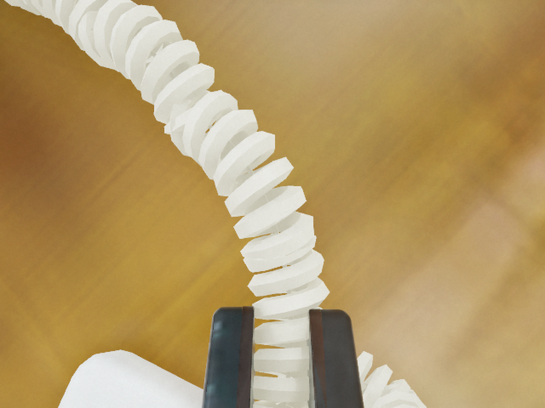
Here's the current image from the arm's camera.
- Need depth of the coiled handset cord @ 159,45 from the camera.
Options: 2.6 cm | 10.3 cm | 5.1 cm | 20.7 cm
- 10.3 cm
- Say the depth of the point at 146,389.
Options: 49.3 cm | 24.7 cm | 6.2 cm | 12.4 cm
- 12.4 cm
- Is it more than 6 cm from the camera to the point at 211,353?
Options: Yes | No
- Yes
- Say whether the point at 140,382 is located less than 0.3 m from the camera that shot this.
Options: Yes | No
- Yes
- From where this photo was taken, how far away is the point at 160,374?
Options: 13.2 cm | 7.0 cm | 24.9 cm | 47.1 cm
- 13.2 cm
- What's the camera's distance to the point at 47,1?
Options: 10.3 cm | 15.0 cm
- 10.3 cm
